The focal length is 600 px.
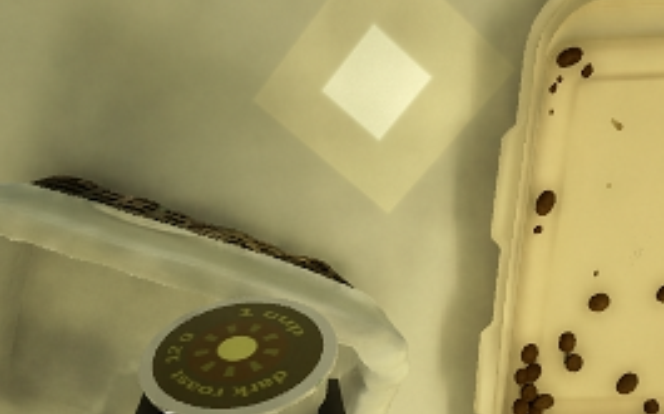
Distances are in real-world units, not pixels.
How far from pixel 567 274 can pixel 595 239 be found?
0.068ft

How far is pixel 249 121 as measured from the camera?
28.4 centimetres

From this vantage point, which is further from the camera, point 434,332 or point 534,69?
point 434,332

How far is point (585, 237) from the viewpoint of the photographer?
30.9 cm

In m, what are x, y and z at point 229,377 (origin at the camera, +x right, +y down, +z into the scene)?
(-0.024, 0.040, 0.134)

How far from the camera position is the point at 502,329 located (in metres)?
0.276

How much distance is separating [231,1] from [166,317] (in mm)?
148

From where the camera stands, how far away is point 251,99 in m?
0.283

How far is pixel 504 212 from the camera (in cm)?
25.9

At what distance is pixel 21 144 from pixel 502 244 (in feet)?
0.727

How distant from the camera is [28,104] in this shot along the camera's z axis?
27.3 cm

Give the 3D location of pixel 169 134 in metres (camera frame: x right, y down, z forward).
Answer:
(-0.077, -0.032, 0.282)

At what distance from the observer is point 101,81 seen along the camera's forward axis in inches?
10.81

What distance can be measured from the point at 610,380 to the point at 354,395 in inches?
6.65

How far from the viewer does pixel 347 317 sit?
0.217 m
